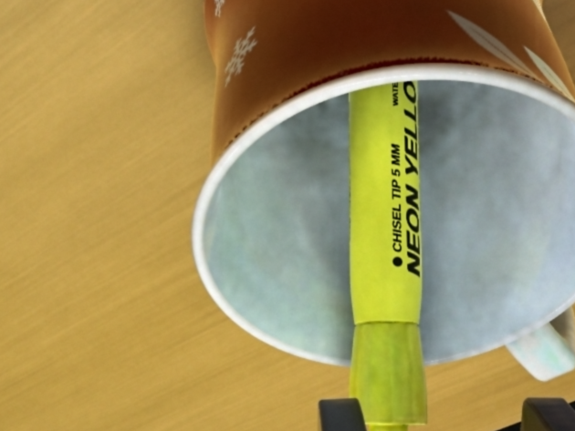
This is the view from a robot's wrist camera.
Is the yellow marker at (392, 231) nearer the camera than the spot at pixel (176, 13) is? yes
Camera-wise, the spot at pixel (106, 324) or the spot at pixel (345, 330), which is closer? the spot at pixel (345, 330)
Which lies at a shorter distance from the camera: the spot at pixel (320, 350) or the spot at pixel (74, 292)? the spot at pixel (320, 350)
